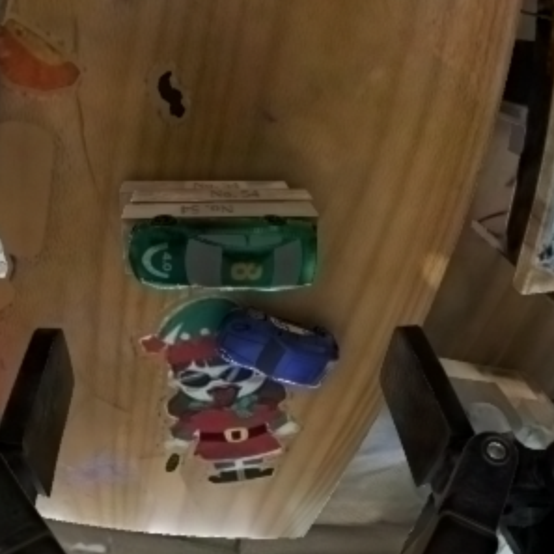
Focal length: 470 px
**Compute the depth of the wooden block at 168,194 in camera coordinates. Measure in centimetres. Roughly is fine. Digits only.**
19

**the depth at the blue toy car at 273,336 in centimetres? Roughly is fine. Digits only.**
24

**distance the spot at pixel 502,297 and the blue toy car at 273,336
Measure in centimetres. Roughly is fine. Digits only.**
155

